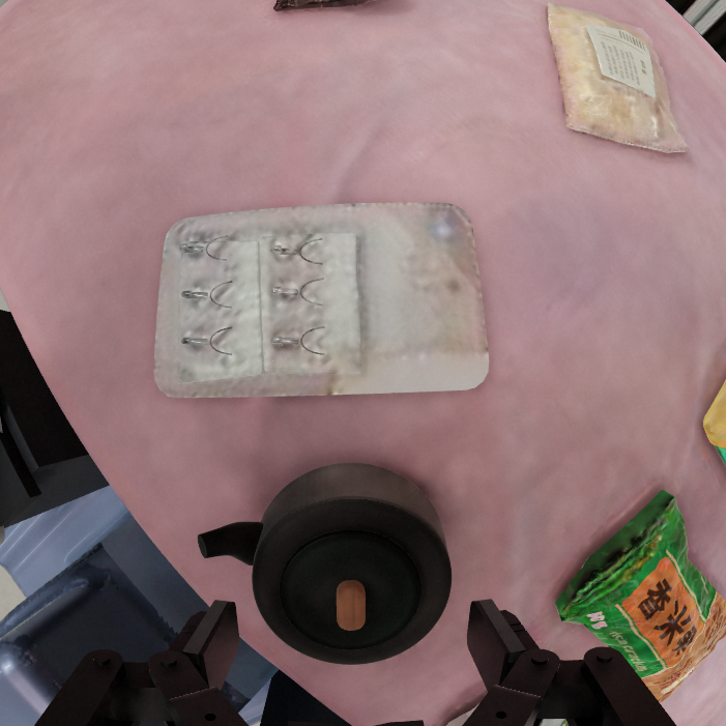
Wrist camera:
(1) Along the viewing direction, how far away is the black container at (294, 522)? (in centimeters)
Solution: 15.7 centimeters
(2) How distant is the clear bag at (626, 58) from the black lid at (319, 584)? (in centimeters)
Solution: 38.8 centimeters
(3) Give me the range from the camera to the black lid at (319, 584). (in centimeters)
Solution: 14.8 centimeters
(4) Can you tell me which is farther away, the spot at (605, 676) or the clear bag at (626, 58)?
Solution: the clear bag at (626, 58)
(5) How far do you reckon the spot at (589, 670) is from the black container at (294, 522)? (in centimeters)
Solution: 12.1 centimeters
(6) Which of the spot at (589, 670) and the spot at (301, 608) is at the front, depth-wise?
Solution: the spot at (589, 670)
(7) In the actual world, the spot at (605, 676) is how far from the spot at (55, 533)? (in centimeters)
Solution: 78.0 centimeters
